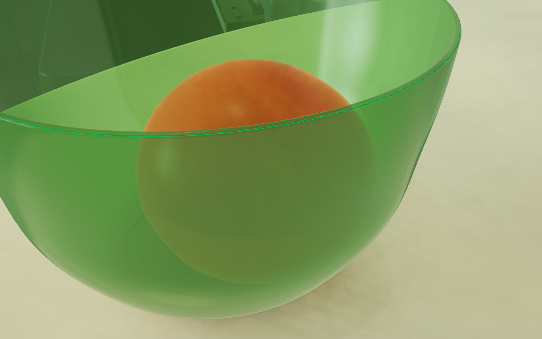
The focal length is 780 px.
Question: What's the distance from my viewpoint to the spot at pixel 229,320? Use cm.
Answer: That's 24.2 centimeters.

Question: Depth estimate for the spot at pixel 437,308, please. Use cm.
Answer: I'd estimate 24.4 centimeters.

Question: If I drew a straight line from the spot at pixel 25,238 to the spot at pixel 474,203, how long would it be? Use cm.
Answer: That's roughly 16.8 centimeters.

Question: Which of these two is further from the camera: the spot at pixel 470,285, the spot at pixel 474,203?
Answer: The spot at pixel 474,203 is the more distant one.

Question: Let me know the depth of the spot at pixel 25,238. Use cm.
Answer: The depth is 28.3 centimeters.

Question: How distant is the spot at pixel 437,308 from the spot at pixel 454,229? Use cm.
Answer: 4.5 centimeters

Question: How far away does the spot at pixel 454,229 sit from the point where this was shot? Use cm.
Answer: It's roughly 28.0 centimeters from the lens.

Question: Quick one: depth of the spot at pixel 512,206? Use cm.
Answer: It's about 29.2 centimeters away.

